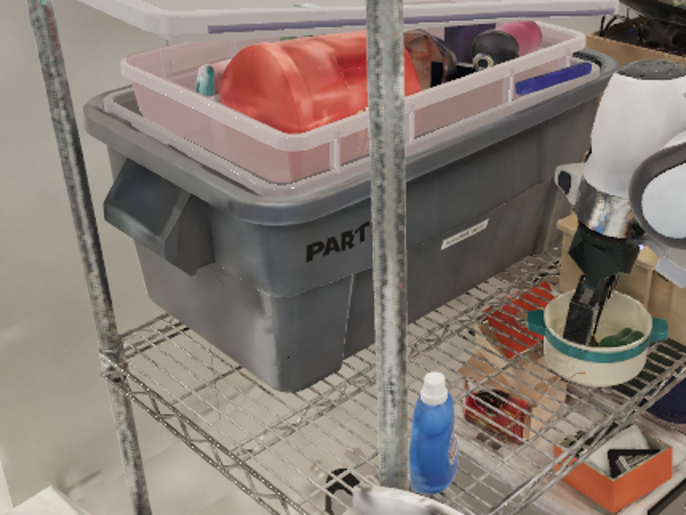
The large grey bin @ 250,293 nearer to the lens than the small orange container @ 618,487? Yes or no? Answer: Yes
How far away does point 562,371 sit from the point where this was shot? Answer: 44.2 in.
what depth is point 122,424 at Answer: 49.6 in from the camera.
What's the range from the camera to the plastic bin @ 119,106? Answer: The plastic bin @ 119,106 sits about 45.4 in away.
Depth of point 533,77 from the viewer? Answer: Roughly 44.4 in from the viewpoint.
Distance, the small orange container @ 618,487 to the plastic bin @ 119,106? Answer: Looks like 36.1 in.
